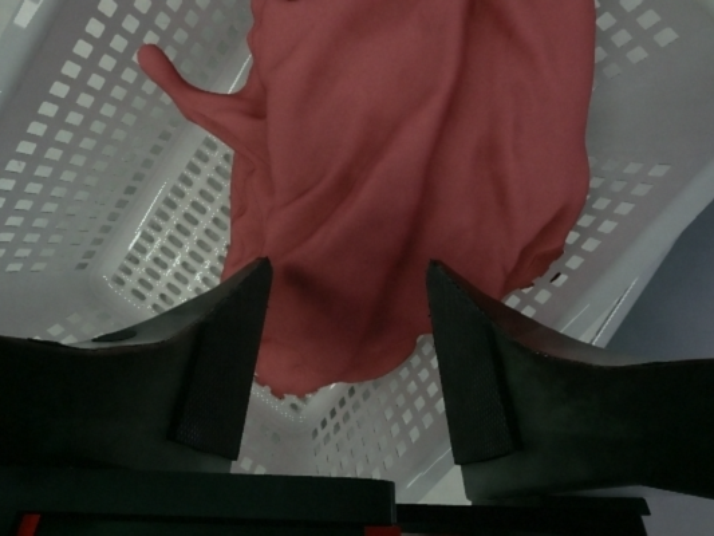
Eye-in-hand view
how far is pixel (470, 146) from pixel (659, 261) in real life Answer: 8.8 in.
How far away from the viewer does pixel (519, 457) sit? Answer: 3.2 in.
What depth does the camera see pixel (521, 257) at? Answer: 7.8 in.
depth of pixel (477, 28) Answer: 6.6 in.
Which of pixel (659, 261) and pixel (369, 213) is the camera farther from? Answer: Pixel (659, 261).
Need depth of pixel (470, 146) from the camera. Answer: 6.7 in.
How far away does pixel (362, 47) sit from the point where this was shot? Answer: 6.4 in.
